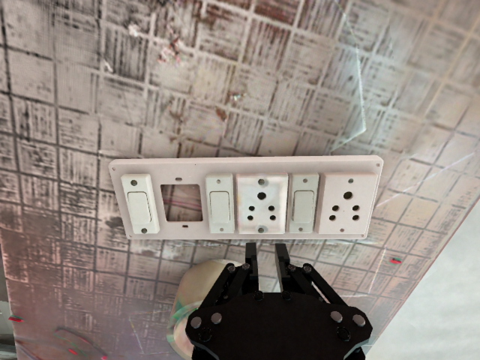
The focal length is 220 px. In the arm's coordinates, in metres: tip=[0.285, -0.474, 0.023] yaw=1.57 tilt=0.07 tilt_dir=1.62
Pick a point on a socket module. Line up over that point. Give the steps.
Socket module: at (343, 202)
Where the gripper would land: (261, 233)
Error right in the picture: about 0.067 m
Error up in the picture: about 0.031 m
Picture right, in the arm's axes = (cos(yaw), sin(yaw)) = (cos(1.57), sin(1.57)) = (0.001, 1.000)
Picture up, in the arm's axes = (-sin(yaw), cos(yaw)) = (-1.000, 0.001)
Move = error right * picture right + error up * picture up = 0.067 * (0.001, 1.000) + 0.031 * (-1.000, 0.001) = (-0.031, 0.067) m
Goal = tip + move = (0.285, -0.474) + (-0.031, 0.067) = (0.254, -0.407) m
Length of the move = sqrt((-0.031)^2 + 0.067^2) = 0.074 m
Lined up to begin with (within 0.02 m)? 0.074 >= 0.02, so no
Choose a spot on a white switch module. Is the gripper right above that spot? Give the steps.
White switch module: at (302, 195)
Where the gripper would land: (261, 233)
Error right in the picture: about 0.034 m
Error up in the picture: about 0.038 m
Picture right, in the arm's axes = (cos(yaw), sin(yaw)) = (cos(1.57), sin(1.57)) = (0.001, 1.000)
Picture up, in the arm's axes = (-sin(yaw), cos(yaw)) = (-1.000, 0.001)
Move = error right * picture right + error up * picture up = 0.034 * (0.001, 1.000) + 0.038 * (-1.000, 0.001) = (-0.038, 0.034) m
Goal = tip + move = (0.285, -0.474) + (-0.038, 0.034) = (0.247, -0.440) m
Length of the move = sqrt((-0.038)^2 + 0.034^2) = 0.051 m
Lined up (within 0.02 m)? 0.051 >= 0.02, so no
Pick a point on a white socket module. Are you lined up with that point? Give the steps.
White socket module: at (268, 197)
Where the gripper would land: (261, 233)
Error right in the picture: about 0.006 m
Error up in the picture: about 0.036 m
Picture right, in the arm's axes = (cos(yaw), sin(yaw)) = (cos(1.57), sin(1.57)) = (0.001, 1.000)
Picture up, in the arm's axes = (-sin(yaw), cos(yaw)) = (-1.000, 0.001)
Move = error right * picture right + error up * picture up = 0.006 * (0.001, 1.000) + 0.036 * (-1.000, 0.001) = (-0.036, 0.006) m
Goal = tip + move = (0.285, -0.474) + (-0.036, 0.006) = (0.249, -0.468) m
Length of the move = sqrt((-0.036)^2 + 0.006^2) = 0.036 m
Lined up (within 0.02 m)? 0.036 >= 0.02, so no
